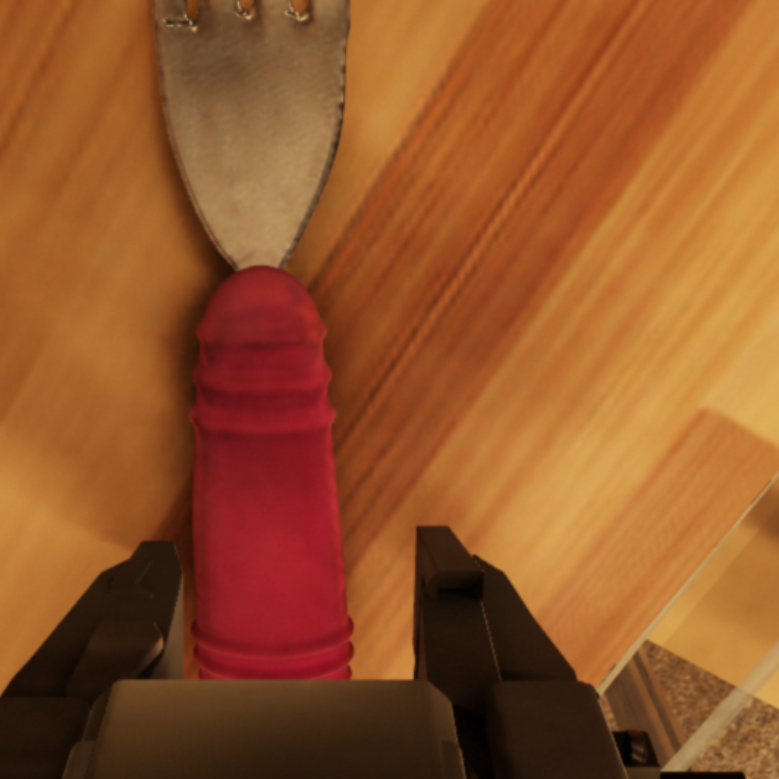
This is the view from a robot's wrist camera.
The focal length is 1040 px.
Tell me how the hand must move, in its own frame, to be at the spot at [644, 160]. (Unit: cm) Round it.
right: 5, up: 6 and forward: 2
What lateral correction lines the TCP up with the spot at [12, 531]? (Unit: cm) Round it.
left: 5
What's the planar correction from the current tool axis to the fork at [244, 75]? (Unit: cm) Round it.
left: 1 and up: 7
Across and up/down, how far is the spot at [502, 201] from where the TCP is pointing? (Unit: cm) Round it.
right: 3 and up: 5
